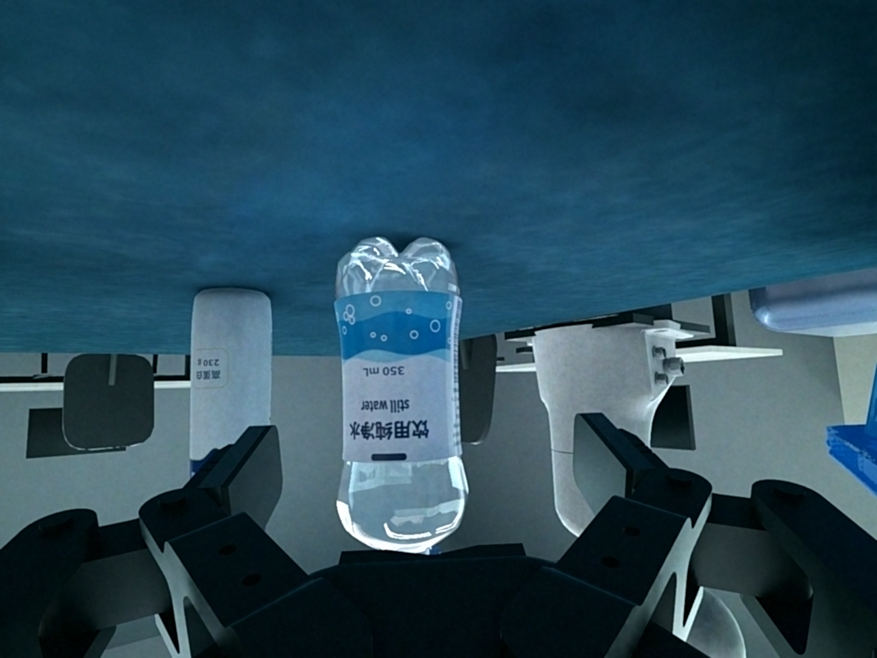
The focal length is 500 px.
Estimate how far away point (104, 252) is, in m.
0.240
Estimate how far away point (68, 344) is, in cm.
58.5
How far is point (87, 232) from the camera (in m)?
0.212
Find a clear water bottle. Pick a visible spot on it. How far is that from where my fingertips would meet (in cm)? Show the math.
Where the fingertips would meet: at (427, 441), depth ≈ 15.2 cm
Clear water bottle: at (397, 323), depth ≈ 21.9 cm
Ahead = object depth - fingertip depth = 21.9 - 15.2 = 6.7 cm
Right of the fingertips ≈ -1.5 cm
Down from the fingertips ≈ -3.6 cm
Distance = √(ahead² + right² + down²) = √(6.7² + (-1.5)² + (-3.6)²) = 7.8 cm
